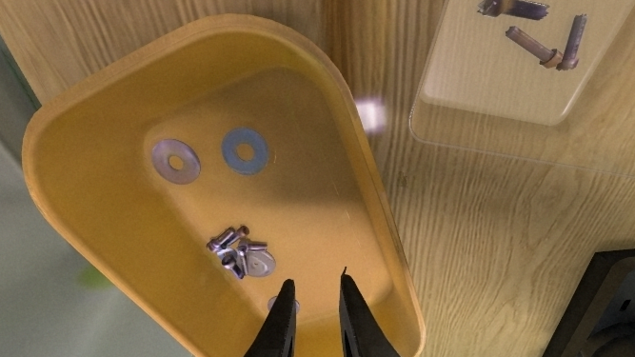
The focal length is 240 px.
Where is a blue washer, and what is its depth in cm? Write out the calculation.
Location: (258, 161)
Edge pixels: (220, 151), (269, 151)
Span in the image = 269 - 220 = 49 px
Real span ≈ 3.3 cm
Depth = focal length · real span / span in the image = 240 · 3.3 / 49 = 16.2 cm
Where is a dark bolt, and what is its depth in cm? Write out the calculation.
Location: (496, 7)
Edge pixels: (483, 0), (548, 13)
Span in the image = √((548 - 483)² + (13 - 0)²) = 66 px
Real span ≈ 3.5 cm
Depth = focal length · real span / span in the image = 240 · 3.5 / 66 = 12.7 cm
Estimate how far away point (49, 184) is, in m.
0.115
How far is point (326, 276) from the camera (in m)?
0.217
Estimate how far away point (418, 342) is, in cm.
16.5
